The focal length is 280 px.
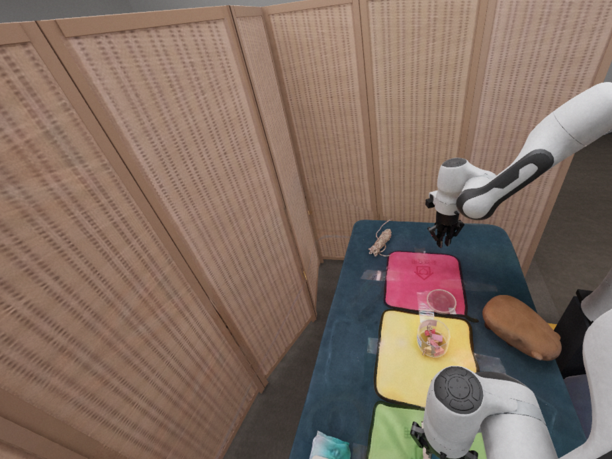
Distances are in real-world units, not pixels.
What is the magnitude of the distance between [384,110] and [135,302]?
134.2cm

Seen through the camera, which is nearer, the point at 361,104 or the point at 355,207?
the point at 361,104

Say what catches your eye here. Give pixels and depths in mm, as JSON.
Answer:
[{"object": "clear jar", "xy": [441, 348], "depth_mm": 797}, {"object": "pink towel", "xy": [412, 272], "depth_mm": 1091}, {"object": "brown plush toy", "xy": [517, 333], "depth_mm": 744}]

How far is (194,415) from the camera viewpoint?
1.24 m

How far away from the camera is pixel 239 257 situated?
124.4cm

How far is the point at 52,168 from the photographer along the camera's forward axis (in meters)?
0.70

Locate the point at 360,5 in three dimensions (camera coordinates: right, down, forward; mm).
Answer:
(248, -983, 1135)

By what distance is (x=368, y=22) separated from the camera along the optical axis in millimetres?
1172

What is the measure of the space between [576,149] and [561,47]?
847mm

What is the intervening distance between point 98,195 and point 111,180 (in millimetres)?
47

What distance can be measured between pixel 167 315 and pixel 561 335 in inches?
55.16

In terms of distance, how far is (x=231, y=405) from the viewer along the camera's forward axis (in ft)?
4.73

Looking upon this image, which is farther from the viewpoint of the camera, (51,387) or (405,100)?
(405,100)

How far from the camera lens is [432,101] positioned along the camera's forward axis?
1.33 m

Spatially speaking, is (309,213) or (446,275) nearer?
(446,275)

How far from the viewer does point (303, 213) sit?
1.83 meters

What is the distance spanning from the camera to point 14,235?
672 mm

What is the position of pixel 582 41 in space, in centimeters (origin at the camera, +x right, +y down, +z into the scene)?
(113.0, -76.4, 94.5)
